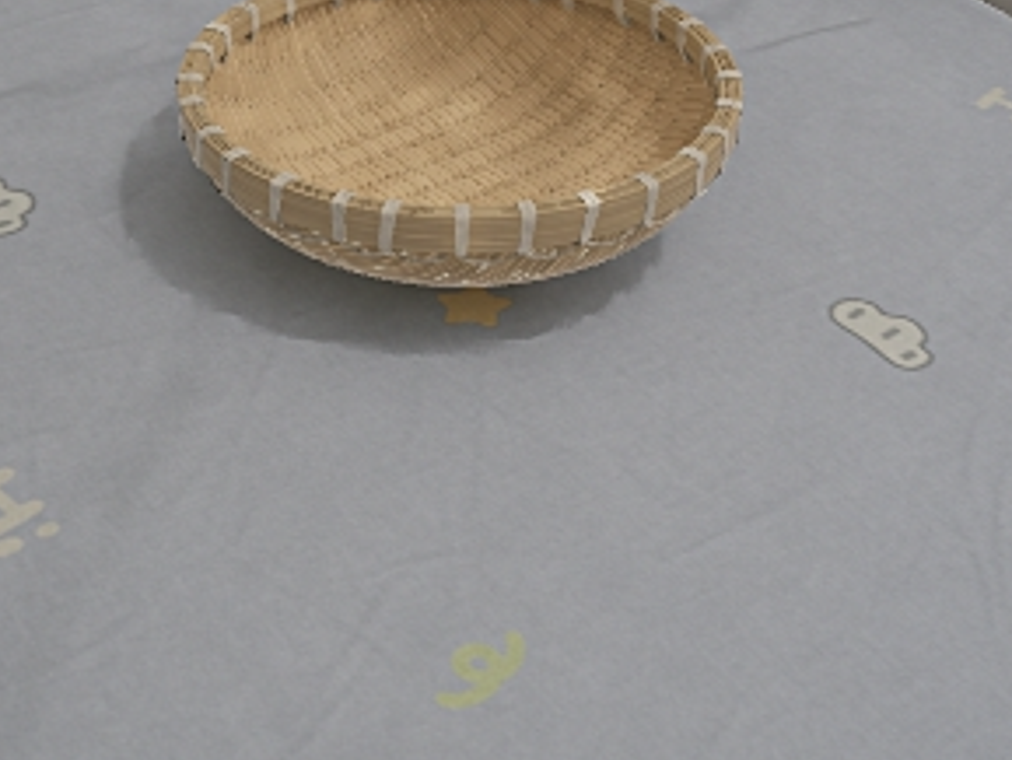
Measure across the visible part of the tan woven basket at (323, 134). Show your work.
Physical size ~ 26.8 cm
Opposite edges: (178, 122), (742, 122)
Apparent size = 742 - 178 = 564 px
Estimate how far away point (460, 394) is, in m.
0.821
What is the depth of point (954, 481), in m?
0.787
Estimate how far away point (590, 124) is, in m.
0.998
